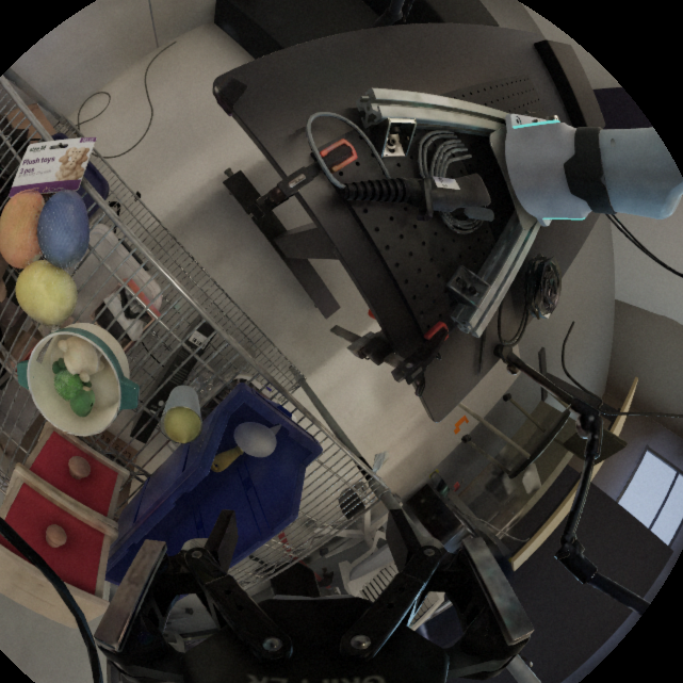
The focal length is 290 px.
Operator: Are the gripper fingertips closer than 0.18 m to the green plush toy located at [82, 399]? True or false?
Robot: false
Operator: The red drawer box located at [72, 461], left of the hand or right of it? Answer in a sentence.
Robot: The red drawer box located at [72, 461] is positioned to the gripper's left.
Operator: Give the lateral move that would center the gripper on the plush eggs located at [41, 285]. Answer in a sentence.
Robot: In the left-right direction, the plush eggs located at [41, 285] is displaced from the claw by 27 cm to the left.
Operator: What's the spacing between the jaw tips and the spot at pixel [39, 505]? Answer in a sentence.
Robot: The Euclidean distance from the gripper fingertips to the spot at pixel [39, 505] is 30 cm.
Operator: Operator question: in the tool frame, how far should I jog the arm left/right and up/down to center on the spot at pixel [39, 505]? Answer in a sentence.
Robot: To line the gripper up with the spot at pixel [39, 505] in its own frame, it should move 29 cm to the left and 7 cm down.
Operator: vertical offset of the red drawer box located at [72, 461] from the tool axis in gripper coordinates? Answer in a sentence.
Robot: In the gripper frame, the vertical correction needed to align with the red drawer box located at [72, 461] is 4 cm down.
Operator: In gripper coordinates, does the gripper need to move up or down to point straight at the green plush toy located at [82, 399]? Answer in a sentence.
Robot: In the gripper frame, the vertical direction toward the green plush toy located at [82, 399] is up.
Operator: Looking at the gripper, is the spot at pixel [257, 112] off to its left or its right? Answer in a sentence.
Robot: In this image, the spot at pixel [257, 112] sits on the gripper's left.
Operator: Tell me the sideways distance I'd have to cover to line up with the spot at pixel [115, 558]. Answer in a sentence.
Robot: With respect to the gripper tips, the lateral displacement of the spot at pixel [115, 558] is 24 cm to the left.
